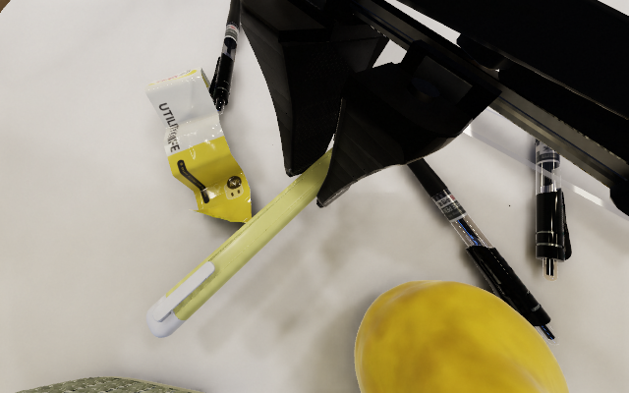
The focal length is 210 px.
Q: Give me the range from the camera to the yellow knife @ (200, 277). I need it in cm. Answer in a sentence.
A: Seen from the camera, the yellow knife @ (200, 277) lies at a depth of 8.9 centimetres.
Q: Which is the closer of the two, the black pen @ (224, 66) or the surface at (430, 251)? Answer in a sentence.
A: Of the black pen @ (224, 66) and the surface at (430, 251), nearest the camera position is the surface at (430, 251).
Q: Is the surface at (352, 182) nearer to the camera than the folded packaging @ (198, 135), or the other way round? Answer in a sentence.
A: Of the two, the folded packaging @ (198, 135) and the surface at (352, 182), the one nearest the camera is the surface at (352, 182).
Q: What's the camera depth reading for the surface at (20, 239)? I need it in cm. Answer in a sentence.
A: From where the picture was taken, the surface at (20, 239) is about 14.2 centimetres away.
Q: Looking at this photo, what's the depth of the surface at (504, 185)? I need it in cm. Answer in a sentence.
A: The surface at (504, 185) is at a depth of 14.5 centimetres.
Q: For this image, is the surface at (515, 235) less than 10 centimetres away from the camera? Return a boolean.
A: false
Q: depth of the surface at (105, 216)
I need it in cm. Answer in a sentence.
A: Relative to the camera, the surface at (105, 216) sits at a depth of 14.5 centimetres.
